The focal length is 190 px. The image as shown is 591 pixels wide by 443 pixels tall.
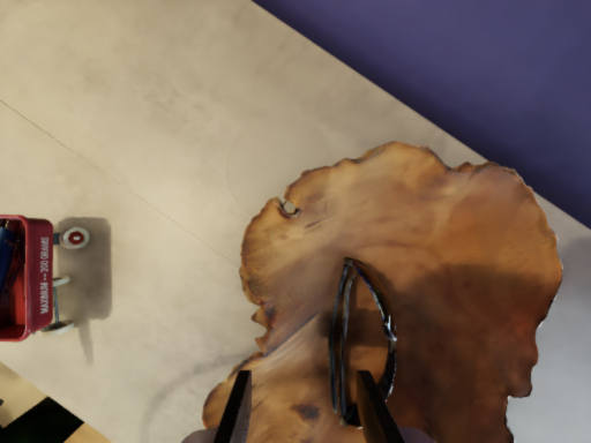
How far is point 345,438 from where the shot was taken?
6.47 inches

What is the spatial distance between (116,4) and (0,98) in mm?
151

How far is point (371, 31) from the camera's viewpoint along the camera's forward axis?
16.7cm

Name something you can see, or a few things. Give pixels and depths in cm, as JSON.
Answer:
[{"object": "sunglasses", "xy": [390, 363], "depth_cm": 14.6}, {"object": "red toy cart", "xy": [20, 307], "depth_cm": 17.0}]

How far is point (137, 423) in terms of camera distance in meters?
0.195

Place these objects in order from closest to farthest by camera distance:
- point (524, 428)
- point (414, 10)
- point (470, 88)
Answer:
point (414, 10)
point (470, 88)
point (524, 428)

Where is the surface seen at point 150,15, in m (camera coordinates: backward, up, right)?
(-0.190, 0.204, -0.143)

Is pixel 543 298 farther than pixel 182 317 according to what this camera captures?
No

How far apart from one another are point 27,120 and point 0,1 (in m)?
0.122

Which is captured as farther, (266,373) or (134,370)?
(134,370)

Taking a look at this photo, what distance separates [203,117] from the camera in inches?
7.47

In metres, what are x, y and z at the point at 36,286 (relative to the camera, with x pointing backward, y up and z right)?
(-0.157, -0.053, -0.211)

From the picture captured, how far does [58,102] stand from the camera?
7.59 inches

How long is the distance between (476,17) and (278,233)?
0.191 m

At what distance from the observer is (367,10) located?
0.154 meters

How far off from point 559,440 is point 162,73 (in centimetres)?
52.8

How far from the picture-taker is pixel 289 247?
15.1cm

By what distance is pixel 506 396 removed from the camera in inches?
5.70
